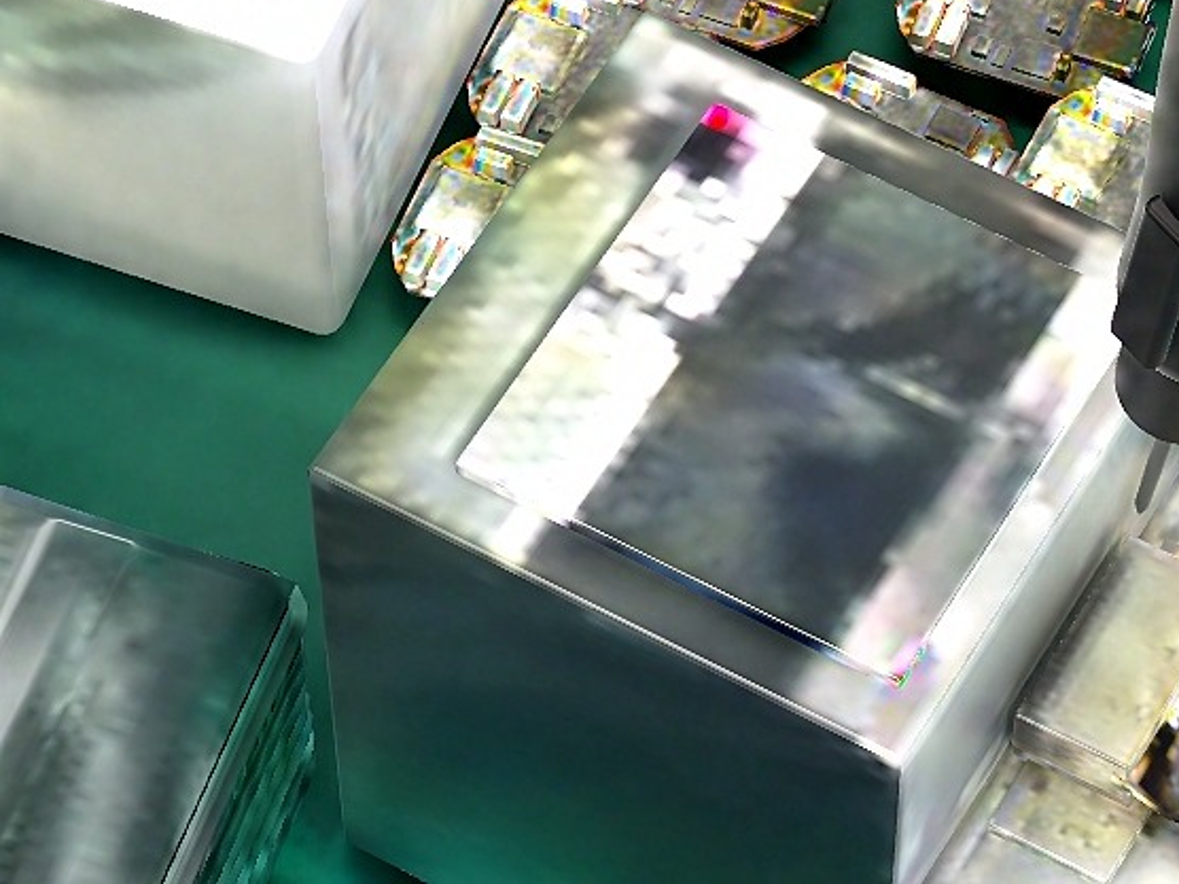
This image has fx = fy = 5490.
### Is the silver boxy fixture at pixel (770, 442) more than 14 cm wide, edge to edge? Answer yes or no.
No.

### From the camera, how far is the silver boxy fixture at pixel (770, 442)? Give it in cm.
107.3 cm.

